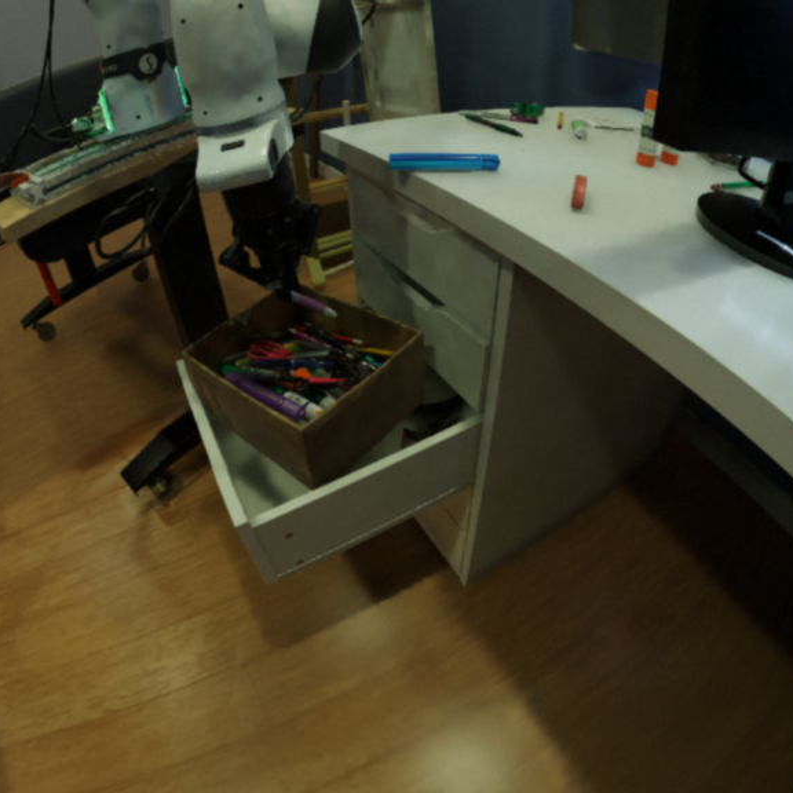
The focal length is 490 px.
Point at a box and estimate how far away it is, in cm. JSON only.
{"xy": [315, 463], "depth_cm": 51.2}
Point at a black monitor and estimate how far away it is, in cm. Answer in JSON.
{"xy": [745, 77], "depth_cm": 20.6}
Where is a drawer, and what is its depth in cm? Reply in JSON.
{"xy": [467, 267], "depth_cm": 50.0}
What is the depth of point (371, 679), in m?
0.775
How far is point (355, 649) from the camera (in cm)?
81.8
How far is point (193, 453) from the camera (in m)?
1.157
